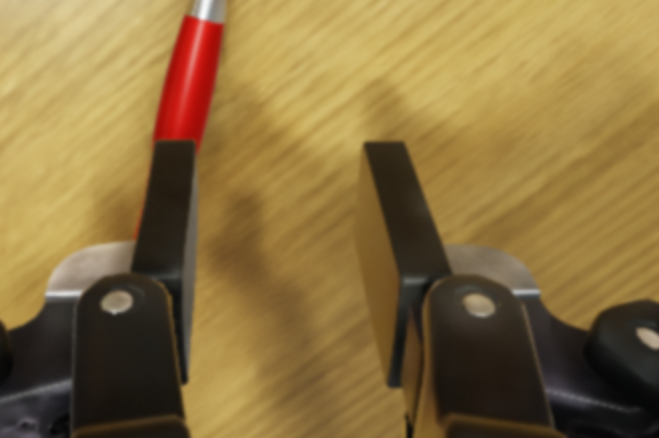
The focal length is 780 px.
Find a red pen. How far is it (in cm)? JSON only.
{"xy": [193, 51], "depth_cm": 19.1}
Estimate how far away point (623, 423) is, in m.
0.088
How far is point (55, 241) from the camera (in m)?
0.217
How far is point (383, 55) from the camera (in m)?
0.206
